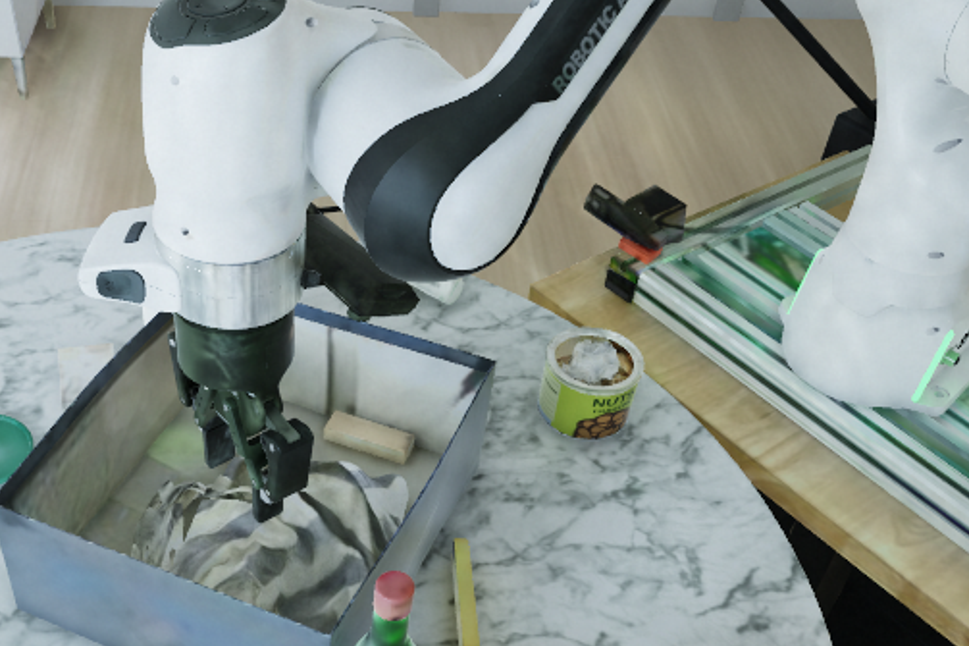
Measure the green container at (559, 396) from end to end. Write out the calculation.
Real size ≈ 10.3 cm
Opposite edges: (580, 439), (600, 328)
Size in pixels = sqrt((600 - 580)^2 + (439 - 328)^2) = 113 px
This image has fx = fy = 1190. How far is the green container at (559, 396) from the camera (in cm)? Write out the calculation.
Distance = focal length * real size / size in pixels = 1190 * 10.3 / 113 = 108.5 cm
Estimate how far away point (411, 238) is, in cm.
60.0
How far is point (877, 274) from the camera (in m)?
1.02
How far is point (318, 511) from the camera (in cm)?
90.4
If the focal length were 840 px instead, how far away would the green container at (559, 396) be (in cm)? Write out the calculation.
Distance = focal length * real size / size in pixels = 840 * 10.3 / 113 = 76.6 cm
